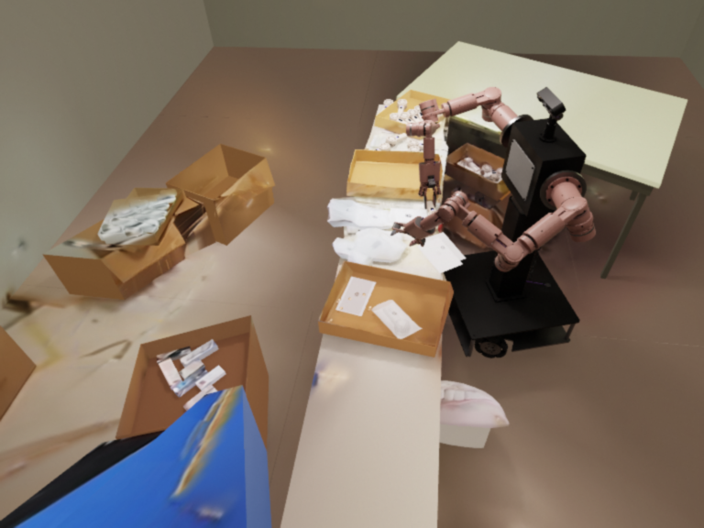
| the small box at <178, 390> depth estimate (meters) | 2.15 |
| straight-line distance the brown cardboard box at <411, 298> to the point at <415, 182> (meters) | 0.77 |
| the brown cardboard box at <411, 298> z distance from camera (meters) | 1.96 |
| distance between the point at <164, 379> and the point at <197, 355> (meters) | 0.17 |
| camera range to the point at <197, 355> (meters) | 2.26 |
